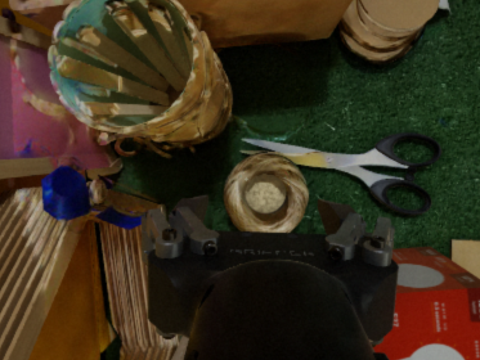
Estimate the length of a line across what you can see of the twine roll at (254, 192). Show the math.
Real size ≈ 6.3 cm
Edge pixels: (223, 192), (308, 192)
Size in the image = 308 − 223 = 85 px
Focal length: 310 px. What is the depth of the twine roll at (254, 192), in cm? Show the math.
Depth = focal length × real size / size in the image = 310 × 6.3 / 85 = 23.0 cm
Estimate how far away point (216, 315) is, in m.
0.07
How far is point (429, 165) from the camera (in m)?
0.25
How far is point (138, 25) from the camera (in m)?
0.17
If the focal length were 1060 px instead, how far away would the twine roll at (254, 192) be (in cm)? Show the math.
Depth = focal length × real size / size in the image = 1060 × 6.3 / 85 = 78.6 cm
